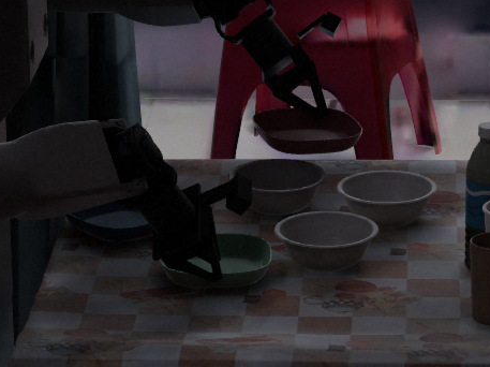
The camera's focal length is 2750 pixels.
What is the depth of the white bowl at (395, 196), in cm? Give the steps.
Physical span: about 11.2 cm
Edges: (345, 199), (428, 199)
Span in the image = 428 - 345 = 83 px
Distance = focal length * physical span / span in the image = 2750 * 11.2 / 83 = 371.1 cm
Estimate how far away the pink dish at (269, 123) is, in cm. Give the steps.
Physical span: about 14.7 cm
Edges: (257, 130), (362, 130)
Span in the image = 362 - 257 = 105 px
Distance = focal length * physical span / span in the image = 2750 * 14.7 / 105 = 385.0 cm
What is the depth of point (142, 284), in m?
3.53
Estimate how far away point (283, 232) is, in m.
3.60
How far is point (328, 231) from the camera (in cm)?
363.7
